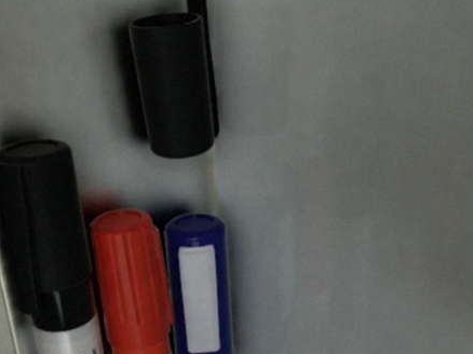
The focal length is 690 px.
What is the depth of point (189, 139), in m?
0.158
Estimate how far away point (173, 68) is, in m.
0.150
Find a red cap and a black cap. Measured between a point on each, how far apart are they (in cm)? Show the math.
Red cap: pixel (111, 233), depth ≈ 15.7 cm
Black cap: pixel (46, 262), depth ≈ 14.8 cm
Gap across the image ≈ 1.3 cm
Depth gap = 15.7 - 14.8 = 0.9 cm
Straight-line distance = √(gap across the image² + depth gap²) = √(1.3² + 0.9²) = 1.6 cm
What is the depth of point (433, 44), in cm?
11.4
